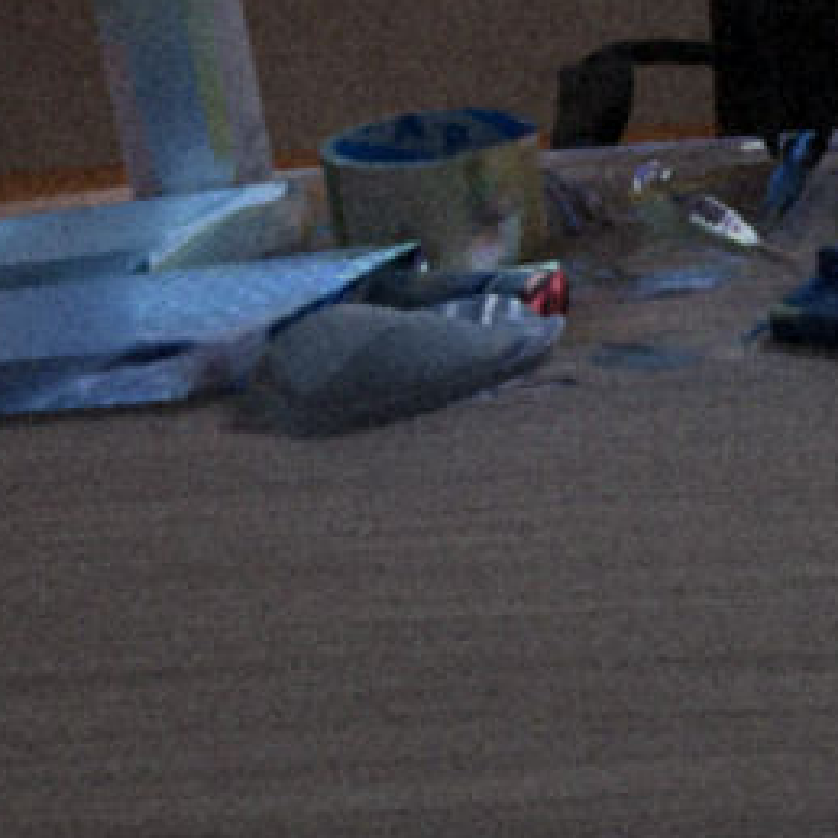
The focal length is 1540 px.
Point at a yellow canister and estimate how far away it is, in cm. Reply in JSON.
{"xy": [192, 63], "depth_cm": 67.4}
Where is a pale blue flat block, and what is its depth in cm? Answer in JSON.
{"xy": [228, 308], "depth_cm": 55.5}
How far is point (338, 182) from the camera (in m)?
0.617
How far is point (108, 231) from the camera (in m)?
0.651
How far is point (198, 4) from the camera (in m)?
0.668
